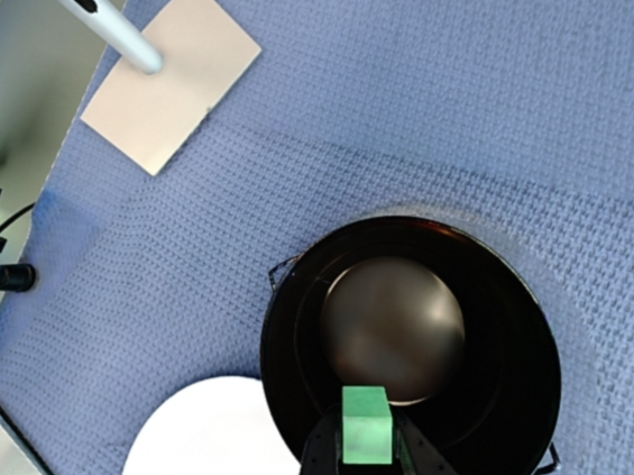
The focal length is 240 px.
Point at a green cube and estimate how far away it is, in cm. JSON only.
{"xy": [370, 421], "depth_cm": 9.8}
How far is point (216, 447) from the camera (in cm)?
24.0
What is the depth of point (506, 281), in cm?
14.1
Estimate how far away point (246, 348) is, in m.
0.249
